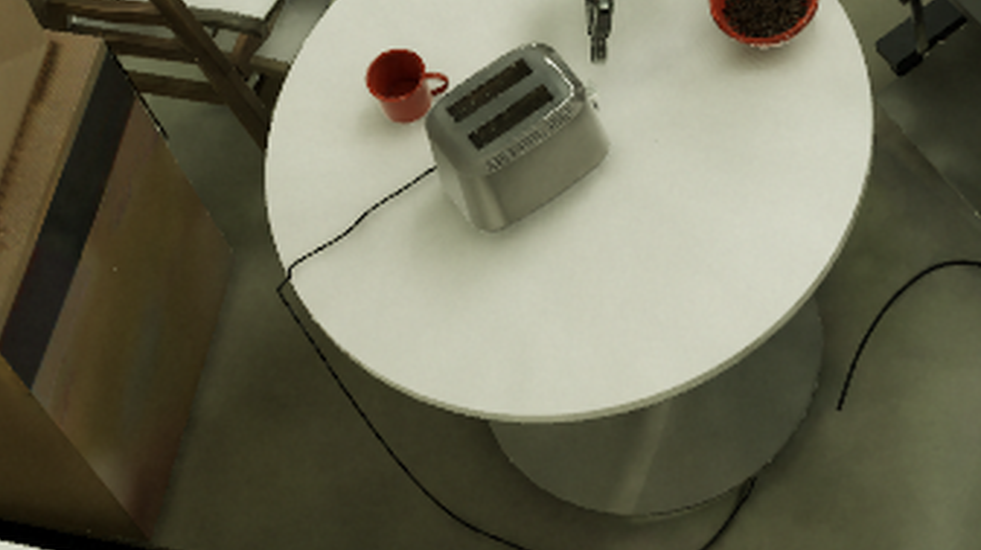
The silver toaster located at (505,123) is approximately 0.27 m in width.
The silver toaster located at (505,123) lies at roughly 4.53 m from the camera.
